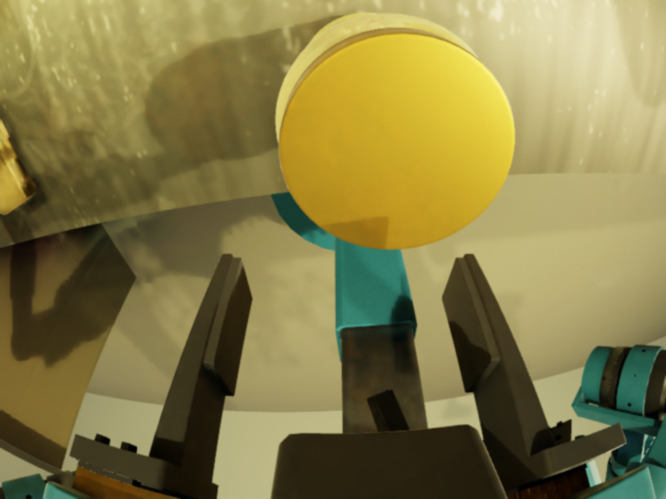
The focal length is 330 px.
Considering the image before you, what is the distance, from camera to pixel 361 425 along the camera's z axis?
1.365ft

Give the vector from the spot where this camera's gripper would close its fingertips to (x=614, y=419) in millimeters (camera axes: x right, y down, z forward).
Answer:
(298, 173, 110)

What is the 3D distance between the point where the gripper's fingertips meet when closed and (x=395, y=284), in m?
0.50

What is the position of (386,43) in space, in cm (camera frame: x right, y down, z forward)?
(1.6, -6.4, 8.6)

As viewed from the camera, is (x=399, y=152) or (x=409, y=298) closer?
(x=399, y=152)

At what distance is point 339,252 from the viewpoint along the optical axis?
680 millimetres

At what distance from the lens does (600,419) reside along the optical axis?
248 millimetres

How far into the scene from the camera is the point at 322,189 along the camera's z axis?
12.3 cm

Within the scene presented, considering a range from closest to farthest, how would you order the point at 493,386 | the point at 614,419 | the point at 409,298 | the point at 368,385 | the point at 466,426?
the point at 466,426 → the point at 493,386 → the point at 614,419 → the point at 368,385 → the point at 409,298

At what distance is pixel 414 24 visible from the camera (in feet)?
0.32

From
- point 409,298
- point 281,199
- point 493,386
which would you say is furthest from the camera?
point 281,199

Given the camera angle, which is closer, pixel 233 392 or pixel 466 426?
pixel 466 426

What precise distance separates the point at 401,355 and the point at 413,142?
447 mm

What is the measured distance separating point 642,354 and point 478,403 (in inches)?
12.69

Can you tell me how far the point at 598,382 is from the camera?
262mm

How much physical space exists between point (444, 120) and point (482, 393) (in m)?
0.09

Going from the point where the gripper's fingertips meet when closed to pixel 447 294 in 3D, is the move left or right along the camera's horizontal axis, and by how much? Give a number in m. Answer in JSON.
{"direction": "right", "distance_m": 0.036}

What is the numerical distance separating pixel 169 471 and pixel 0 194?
0.45 meters

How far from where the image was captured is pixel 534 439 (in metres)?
0.06

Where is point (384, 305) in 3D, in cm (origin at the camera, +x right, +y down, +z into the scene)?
(9.1, 9.8, 56.5)

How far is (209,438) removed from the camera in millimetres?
75

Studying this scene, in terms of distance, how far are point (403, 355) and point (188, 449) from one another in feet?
1.56

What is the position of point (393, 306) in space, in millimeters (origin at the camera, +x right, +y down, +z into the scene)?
(106, 100, 562)

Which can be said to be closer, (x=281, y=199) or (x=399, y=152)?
(x=399, y=152)

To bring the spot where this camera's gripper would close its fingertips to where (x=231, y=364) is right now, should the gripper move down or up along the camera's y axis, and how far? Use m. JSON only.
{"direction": "down", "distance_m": 0.024}

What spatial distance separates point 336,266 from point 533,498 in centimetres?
61.0

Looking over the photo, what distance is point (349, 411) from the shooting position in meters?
0.43
